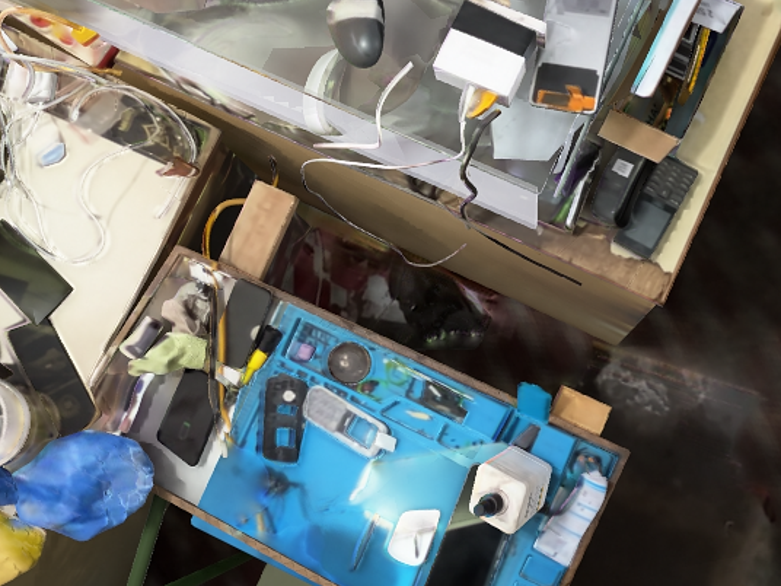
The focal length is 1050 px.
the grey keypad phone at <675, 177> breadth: 0.05 m
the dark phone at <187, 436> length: 0.12 m
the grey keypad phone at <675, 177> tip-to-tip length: 0.14 m
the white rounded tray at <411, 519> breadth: 0.05 m
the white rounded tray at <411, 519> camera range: 1.38 m
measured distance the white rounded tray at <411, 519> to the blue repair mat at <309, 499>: 0.14 m
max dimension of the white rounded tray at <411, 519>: 0.07 m
